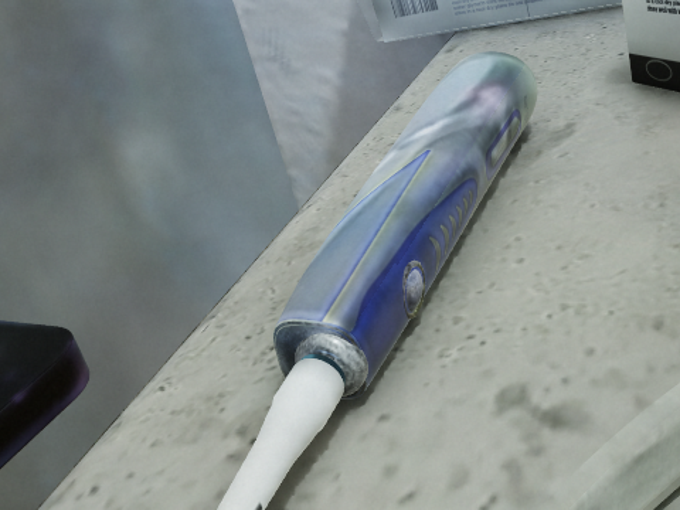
From the viewpoint of this photo, the electric toothbrush at (367, 247) is 0.218 m away.
Given the point at (95, 210) and the point at (395, 333), the farther one from the lens is the point at (95, 210).
The distance separating the electric toothbrush at (367, 247) and the point at (17, 210) is roughly 0.841 m.
The depth at the point at (68, 14) is 0.815 m.
A string stretched from the point at (146, 468) to the point at (68, 14) would measure 0.696 m.
In this photo, of the point at (17, 210) and the point at (469, 429), the more distant one is the point at (17, 210).
In camera coordinates, the point at (146, 468) has a depth of 0.203 m.
